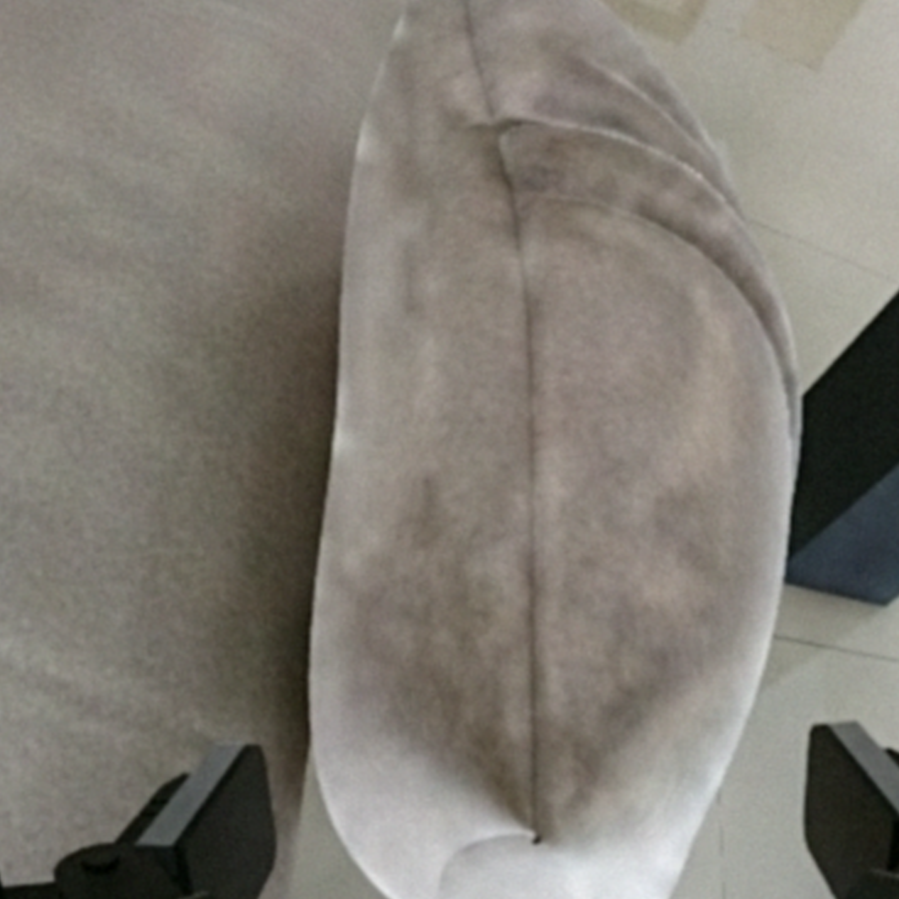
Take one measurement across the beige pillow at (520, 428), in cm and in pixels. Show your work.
Real size ~ 9.4 cm
Opposite edges: (338, 413), (798, 452)
Size in pixels = sqrt((798 - 338)**2 + (452 - 413)**2) = 462 px
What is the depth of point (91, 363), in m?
0.232
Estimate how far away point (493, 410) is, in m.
0.137
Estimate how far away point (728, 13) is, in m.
1.479
